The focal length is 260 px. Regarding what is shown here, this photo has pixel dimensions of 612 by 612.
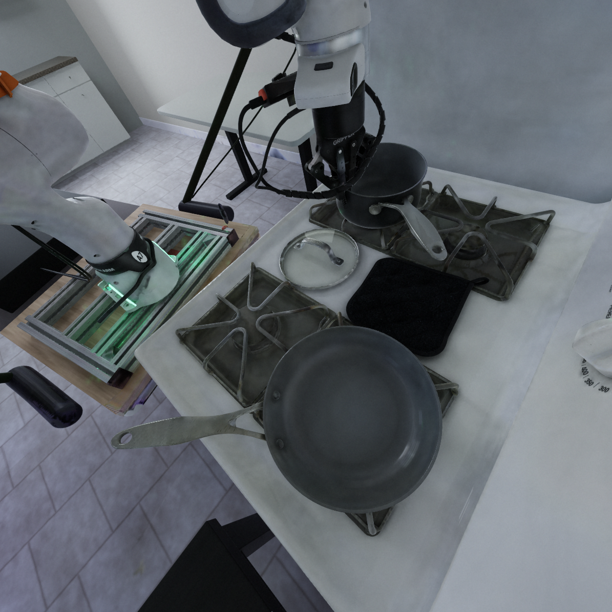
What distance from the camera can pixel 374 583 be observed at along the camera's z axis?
275 mm

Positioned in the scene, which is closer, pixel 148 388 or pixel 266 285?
pixel 266 285

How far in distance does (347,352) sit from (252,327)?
187 millimetres

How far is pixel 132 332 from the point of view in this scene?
0.661 meters

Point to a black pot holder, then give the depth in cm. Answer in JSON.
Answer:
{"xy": [383, 302], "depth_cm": 44.6}

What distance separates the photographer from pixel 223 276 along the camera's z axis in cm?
55.9

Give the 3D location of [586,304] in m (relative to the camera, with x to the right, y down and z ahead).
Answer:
(0.263, -0.001, 0.236)

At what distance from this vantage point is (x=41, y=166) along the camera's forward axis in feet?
1.340

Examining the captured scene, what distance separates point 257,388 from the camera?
17.31 inches

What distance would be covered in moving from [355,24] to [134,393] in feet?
2.410

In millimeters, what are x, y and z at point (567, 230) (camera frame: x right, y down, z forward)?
(487, -140, 471)

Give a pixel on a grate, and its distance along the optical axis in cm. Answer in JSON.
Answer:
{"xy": [489, 247], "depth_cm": 43.9}

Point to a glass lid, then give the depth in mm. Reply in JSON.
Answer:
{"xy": [303, 269], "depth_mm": 518}

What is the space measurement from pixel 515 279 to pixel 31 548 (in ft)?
6.843

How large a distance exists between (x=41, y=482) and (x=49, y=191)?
1.678 meters

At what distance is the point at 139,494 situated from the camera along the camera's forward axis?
1.192 metres

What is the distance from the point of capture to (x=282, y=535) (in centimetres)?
30.3

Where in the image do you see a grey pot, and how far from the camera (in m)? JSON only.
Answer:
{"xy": [373, 204], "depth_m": 0.452}

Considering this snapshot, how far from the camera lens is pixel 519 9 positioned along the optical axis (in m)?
0.402

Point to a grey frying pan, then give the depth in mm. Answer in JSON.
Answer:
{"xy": [359, 426], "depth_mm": 325}

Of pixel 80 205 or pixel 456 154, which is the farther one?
pixel 456 154

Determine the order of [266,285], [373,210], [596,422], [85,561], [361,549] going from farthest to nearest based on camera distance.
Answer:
[85,561]
[266,285]
[373,210]
[361,549]
[596,422]
